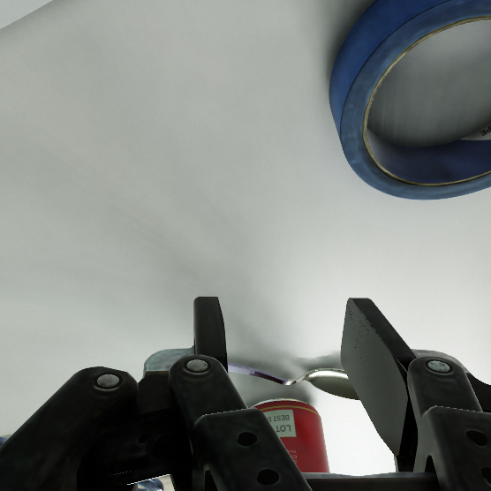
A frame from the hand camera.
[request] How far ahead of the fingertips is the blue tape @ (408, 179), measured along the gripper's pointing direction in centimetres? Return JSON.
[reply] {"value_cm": 8.8}
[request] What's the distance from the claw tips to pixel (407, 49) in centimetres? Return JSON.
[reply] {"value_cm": 10.8}
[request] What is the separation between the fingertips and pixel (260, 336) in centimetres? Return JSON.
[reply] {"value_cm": 21.8}
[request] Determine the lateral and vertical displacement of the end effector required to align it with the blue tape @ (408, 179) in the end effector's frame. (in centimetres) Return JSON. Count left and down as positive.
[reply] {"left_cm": -6.9, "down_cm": -2.3}
